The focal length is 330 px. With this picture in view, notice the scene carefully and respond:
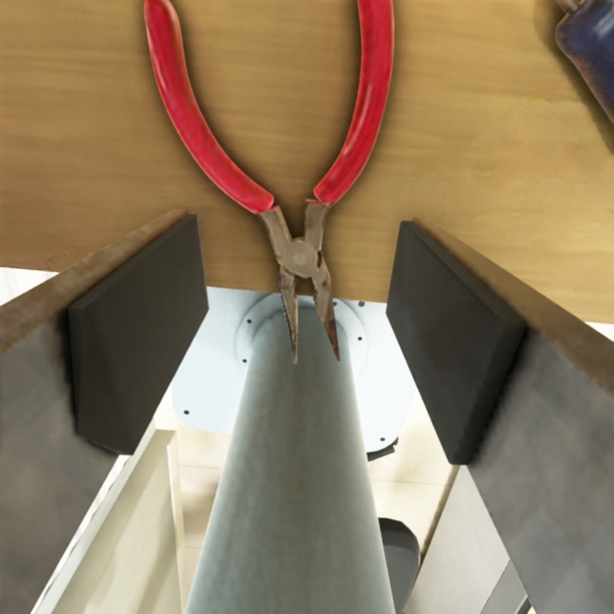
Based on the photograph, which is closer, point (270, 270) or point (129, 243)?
point (129, 243)

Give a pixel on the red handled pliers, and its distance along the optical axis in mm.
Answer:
[376, 83], 94 mm

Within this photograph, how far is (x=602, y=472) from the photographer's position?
31 millimetres

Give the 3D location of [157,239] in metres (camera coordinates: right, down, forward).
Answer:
(-0.030, -0.014, 0.067)

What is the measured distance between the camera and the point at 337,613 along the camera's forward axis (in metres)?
0.20

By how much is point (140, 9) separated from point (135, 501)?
1.15 m

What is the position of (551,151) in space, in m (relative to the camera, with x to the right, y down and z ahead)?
(0.082, -0.052, 0.111)

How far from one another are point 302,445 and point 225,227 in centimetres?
25.3

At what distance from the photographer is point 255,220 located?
12.0 cm

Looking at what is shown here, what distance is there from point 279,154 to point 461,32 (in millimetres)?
64

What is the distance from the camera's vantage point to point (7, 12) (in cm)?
9.7

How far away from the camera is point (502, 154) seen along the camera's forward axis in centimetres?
11.2

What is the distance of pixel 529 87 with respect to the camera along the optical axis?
0.341 ft

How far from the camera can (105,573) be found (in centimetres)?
79.3

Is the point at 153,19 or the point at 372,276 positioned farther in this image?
the point at 372,276

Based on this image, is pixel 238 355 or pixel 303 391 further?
pixel 238 355

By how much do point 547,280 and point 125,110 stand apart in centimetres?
16.2

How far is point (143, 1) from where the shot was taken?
96 millimetres
